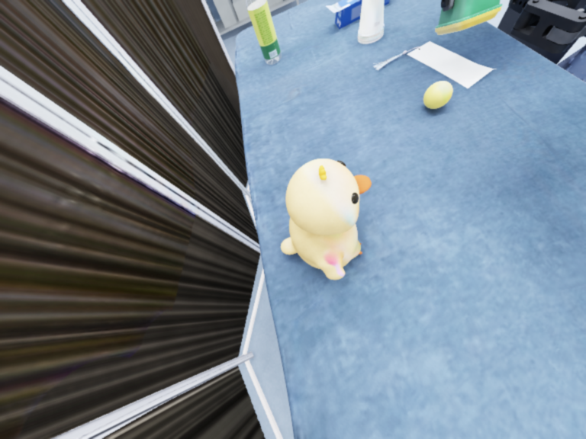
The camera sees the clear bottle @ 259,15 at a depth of 0.566 m.
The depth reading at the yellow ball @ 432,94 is 0.393 m.
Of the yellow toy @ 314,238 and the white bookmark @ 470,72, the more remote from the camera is the white bookmark.
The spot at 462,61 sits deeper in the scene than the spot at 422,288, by 0.162 m.
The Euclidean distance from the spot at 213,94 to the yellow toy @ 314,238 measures 1.119 m.
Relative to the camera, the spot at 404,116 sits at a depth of 0.437 m.
